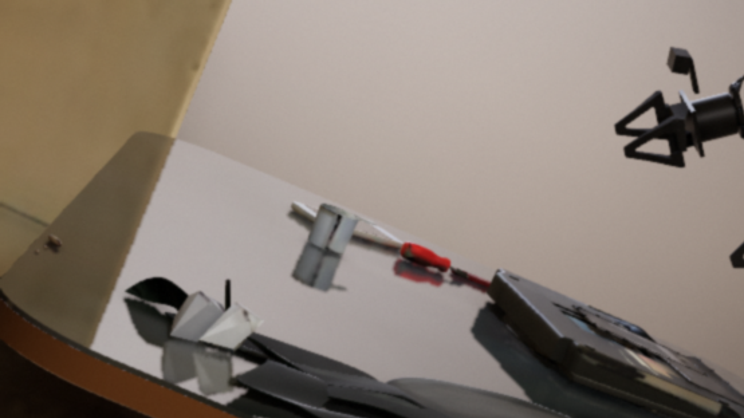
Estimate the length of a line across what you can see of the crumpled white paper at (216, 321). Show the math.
Real span ≈ 6.9 cm
Edges: (178, 311), (253, 331)
Apparent span = √((253 - 178)² + (331 - 311)²) = 78 px
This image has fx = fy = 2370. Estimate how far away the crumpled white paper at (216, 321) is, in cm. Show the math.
Depth = focal length · real span / apparent span = 2370 · 6.9 / 78 = 209.7 cm
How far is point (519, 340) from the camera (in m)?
2.756
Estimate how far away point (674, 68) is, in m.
3.123
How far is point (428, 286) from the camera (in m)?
2.859
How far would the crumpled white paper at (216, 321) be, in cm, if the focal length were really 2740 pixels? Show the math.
Depth = focal length · real span / apparent span = 2740 · 6.9 / 78 = 242.4 cm
